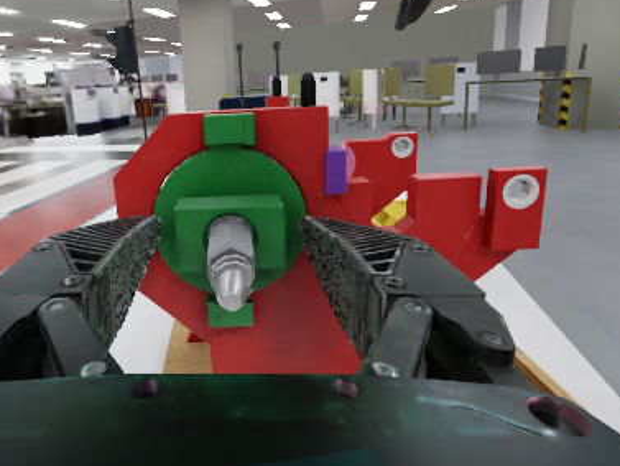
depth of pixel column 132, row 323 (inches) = 14.6
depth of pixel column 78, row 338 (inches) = 2.9
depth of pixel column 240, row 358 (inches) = 8.4
